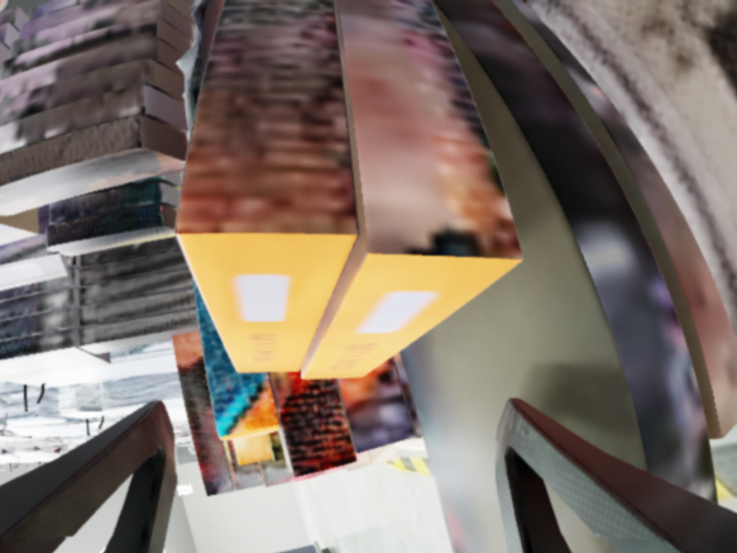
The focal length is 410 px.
Move the jaws to point at the spot at (x=0, y=96): how far each way in meters? Round it.

left 0.19 m, then up 0.10 m

How big is the gap between the gripper tips and the dark hanging package near (x=23, y=354) in meters? Round it.

0.38 m

How far forward, along the gripper's axis, is the spot at (x=0, y=96) from the tips of the jaws in meters? Round it.

0.13 m

Would you say the spot at (x=200, y=372) is less than 0.2 m from the gripper's fingertips? Reply YES or NO.

NO

